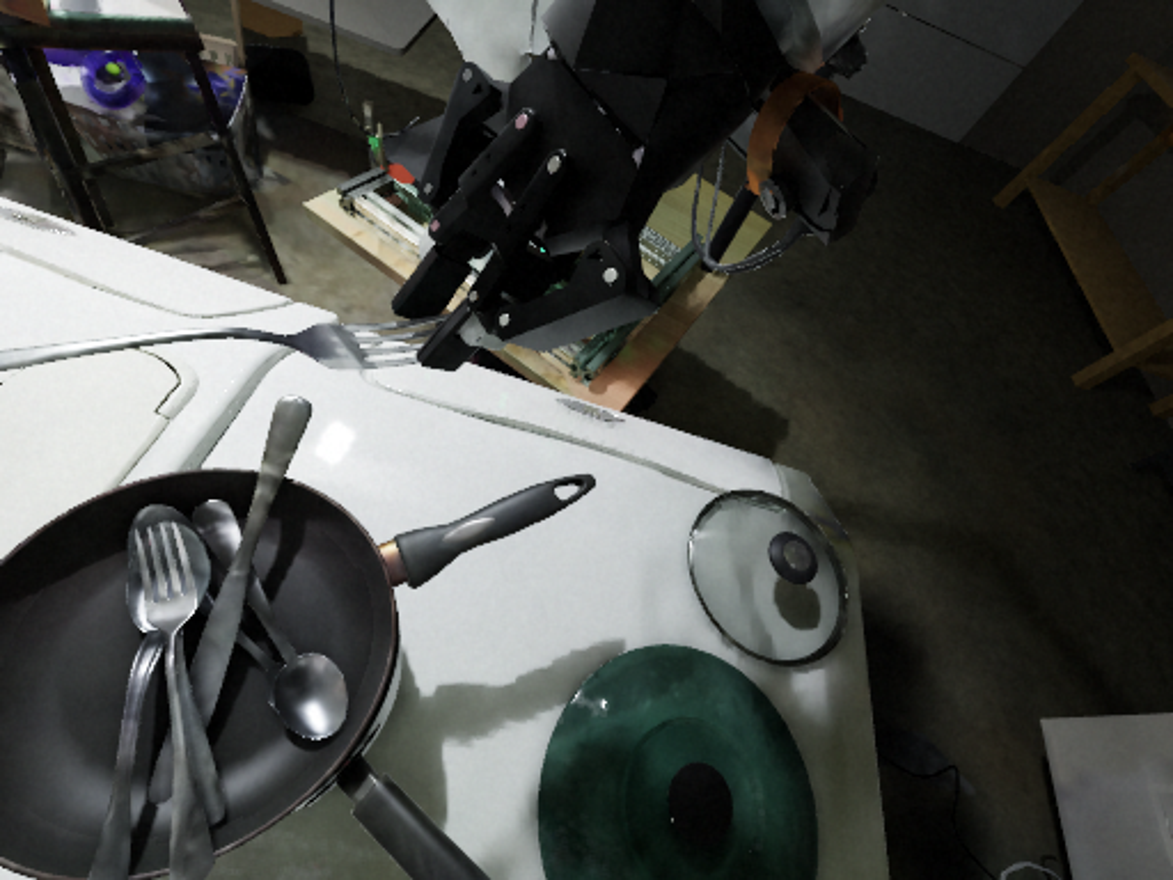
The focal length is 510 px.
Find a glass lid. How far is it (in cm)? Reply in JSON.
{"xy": [743, 564], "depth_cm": 51.9}
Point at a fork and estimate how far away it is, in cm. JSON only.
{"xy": [328, 349], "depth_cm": 21.4}
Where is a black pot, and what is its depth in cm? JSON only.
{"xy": [379, 794], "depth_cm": 28.3}
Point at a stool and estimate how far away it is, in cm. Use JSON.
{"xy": [85, 195], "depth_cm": 123.7}
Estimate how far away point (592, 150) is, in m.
0.179
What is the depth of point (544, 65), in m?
0.193
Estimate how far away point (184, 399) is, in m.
0.474
